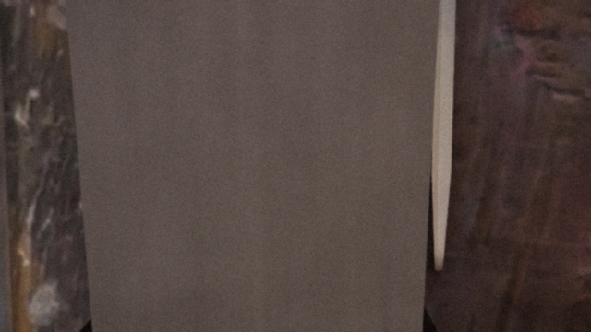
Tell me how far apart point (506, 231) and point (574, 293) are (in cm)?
3.8

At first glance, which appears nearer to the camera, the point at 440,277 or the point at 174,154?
the point at 174,154

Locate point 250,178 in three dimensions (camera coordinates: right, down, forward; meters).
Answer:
(-0.010, 0.003, 0.116)

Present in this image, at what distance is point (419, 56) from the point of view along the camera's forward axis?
110 mm

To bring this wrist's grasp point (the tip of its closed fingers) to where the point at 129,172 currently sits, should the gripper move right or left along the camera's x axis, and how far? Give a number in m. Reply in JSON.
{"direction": "left", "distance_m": 0.030}

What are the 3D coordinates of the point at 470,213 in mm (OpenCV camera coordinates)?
(67, 18, 190)

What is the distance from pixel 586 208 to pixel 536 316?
1.86 inches

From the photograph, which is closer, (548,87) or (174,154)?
(174,154)

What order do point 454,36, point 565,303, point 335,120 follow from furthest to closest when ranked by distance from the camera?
point 565,303 > point 454,36 > point 335,120

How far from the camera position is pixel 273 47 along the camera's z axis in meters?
0.11

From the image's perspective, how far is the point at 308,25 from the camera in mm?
109

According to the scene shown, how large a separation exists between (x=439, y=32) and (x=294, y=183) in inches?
3.68

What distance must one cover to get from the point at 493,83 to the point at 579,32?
0.03m

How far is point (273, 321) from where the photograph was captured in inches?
4.81

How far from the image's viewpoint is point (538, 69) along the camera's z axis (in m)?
0.18

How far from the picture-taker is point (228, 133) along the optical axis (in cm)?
11.4

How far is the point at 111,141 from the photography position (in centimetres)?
11.5

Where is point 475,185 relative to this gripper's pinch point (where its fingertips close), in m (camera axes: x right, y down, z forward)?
(0.077, -0.041, 0.029)

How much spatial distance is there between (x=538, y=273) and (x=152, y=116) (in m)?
0.16

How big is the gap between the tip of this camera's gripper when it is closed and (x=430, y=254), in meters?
0.07

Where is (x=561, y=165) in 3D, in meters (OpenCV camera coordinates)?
(0.100, 0.000, 0.186)

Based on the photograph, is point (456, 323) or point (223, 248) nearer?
point (223, 248)

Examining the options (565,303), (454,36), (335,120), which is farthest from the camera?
(565,303)

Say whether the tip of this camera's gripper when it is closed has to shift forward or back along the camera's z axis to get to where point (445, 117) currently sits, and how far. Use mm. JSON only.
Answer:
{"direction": "forward", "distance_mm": 20}

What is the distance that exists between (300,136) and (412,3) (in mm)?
38

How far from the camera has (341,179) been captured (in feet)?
0.38

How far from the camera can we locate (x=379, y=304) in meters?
0.12
